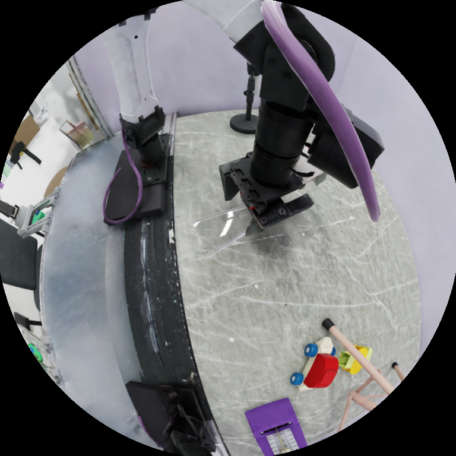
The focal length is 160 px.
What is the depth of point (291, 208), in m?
0.21
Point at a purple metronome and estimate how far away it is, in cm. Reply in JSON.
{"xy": [275, 402], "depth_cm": 16.4}
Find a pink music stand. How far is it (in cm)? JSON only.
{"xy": [351, 350], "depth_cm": 14.9}
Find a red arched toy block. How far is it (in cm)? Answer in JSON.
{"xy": [329, 365], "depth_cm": 15.0}
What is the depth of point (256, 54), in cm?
6.4
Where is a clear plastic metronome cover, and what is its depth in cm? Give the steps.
Location: (234, 223)
Opposite edges: (217, 212), (232, 242)
Size in pixels = sqrt((232 - 217)^2 + (242 - 212)^2) = 34 px
Actual size ≈ 6.4 cm
Depth = focal length * actual size / size in pixels = 160 * 6.4 / 34 = 30.1 cm
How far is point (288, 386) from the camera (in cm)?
18.5
